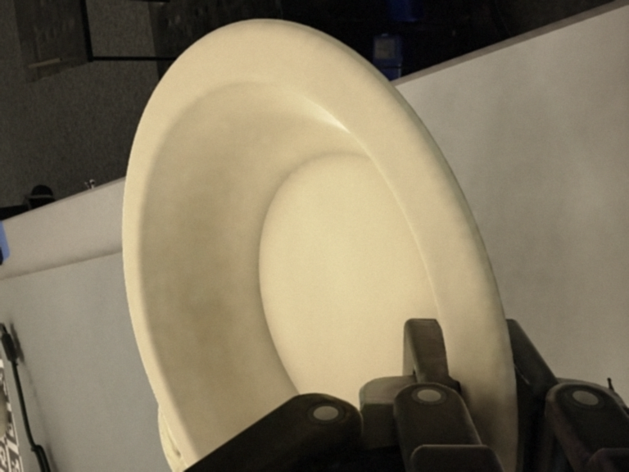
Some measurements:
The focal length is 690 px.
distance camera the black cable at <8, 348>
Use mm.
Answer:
659
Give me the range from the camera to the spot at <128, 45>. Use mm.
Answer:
1942
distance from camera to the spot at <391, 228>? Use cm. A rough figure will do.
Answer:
19
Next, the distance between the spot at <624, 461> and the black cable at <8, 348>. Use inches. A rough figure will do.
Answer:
26
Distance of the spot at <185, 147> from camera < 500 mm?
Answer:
Yes
